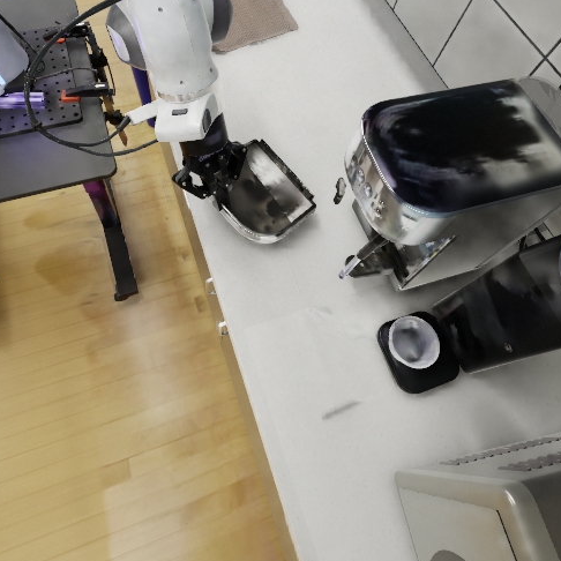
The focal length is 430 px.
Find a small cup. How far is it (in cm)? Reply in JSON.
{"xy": [413, 350], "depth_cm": 66.4}
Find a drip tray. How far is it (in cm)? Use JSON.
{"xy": [269, 219], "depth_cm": 73.3}
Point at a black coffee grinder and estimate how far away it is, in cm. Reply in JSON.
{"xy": [530, 296], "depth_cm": 50.7}
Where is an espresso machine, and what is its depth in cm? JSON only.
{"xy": [465, 177], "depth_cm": 46.8}
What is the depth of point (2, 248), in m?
1.578
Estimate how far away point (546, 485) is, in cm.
36.4
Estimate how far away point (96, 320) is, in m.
1.486
